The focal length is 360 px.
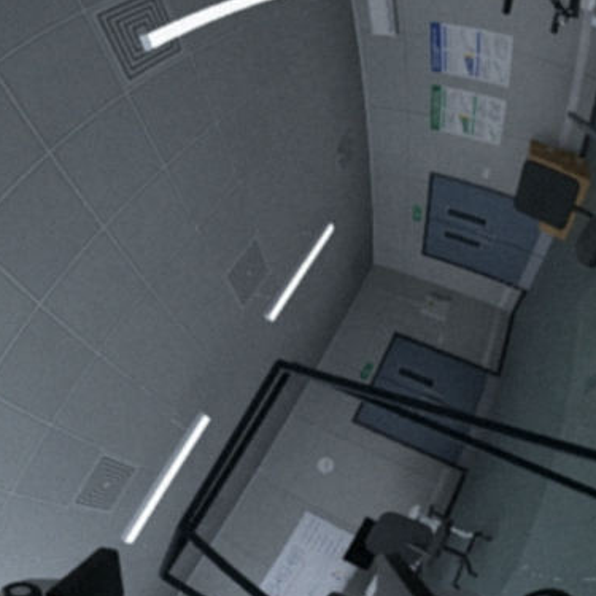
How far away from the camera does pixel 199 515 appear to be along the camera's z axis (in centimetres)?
108.2

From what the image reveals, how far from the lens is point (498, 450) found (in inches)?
42.49

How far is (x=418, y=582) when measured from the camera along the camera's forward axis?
6.8cm

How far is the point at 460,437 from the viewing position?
1133 mm

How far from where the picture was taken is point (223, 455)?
1.117 metres

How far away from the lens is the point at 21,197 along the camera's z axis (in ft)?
4.599

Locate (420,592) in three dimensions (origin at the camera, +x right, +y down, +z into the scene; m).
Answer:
(0.032, 0.070, 0.063)

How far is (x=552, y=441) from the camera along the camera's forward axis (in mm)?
851

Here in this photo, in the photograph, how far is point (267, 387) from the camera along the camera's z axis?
124.4cm

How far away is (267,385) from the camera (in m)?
1.241
